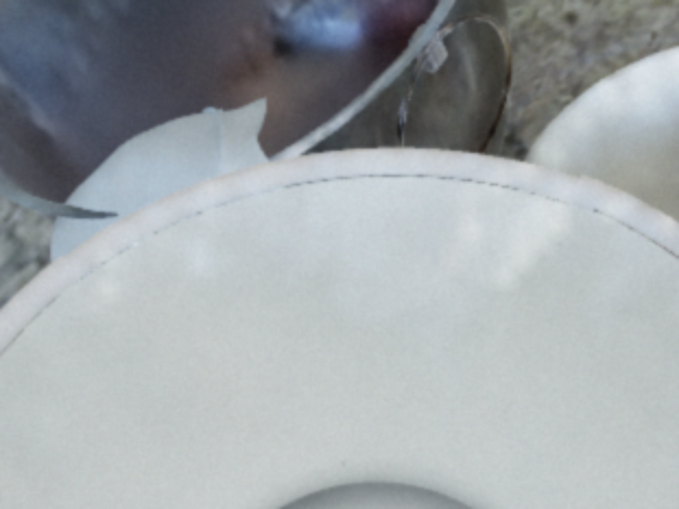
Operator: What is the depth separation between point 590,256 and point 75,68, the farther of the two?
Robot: 34.2 cm
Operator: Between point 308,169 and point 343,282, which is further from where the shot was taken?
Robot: point 343,282
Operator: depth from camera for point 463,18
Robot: 32.2 cm
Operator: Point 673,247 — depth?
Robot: 9.8 cm
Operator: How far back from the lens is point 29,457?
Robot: 10.9 cm
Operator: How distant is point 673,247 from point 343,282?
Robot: 3.8 cm
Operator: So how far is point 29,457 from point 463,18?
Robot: 23.9 cm
